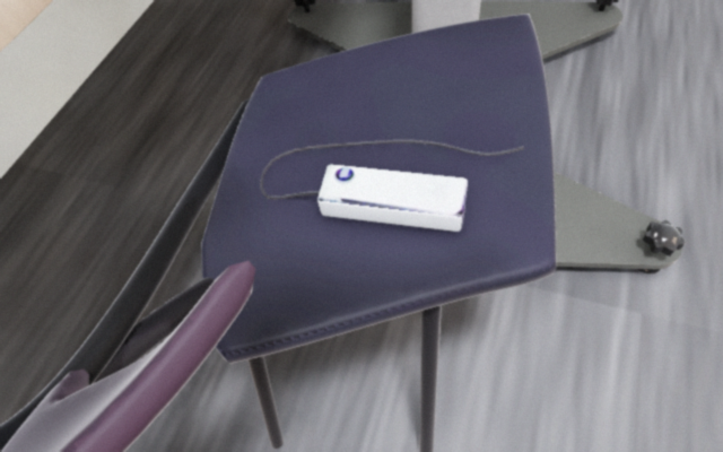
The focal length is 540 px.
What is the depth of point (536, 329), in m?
0.952
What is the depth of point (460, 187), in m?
0.567
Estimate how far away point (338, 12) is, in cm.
143.6
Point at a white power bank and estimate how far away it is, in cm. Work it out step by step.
Location: (432, 210)
Endpoints: (320, 188), (465, 205)
Apparent size = √((465 − 320)² + (205 − 188)²) = 146 px
Real size ≈ 15.4 cm
Depth = focal length × real size ÷ apparent size = 540 × 15.4 ÷ 146 = 57.0 cm
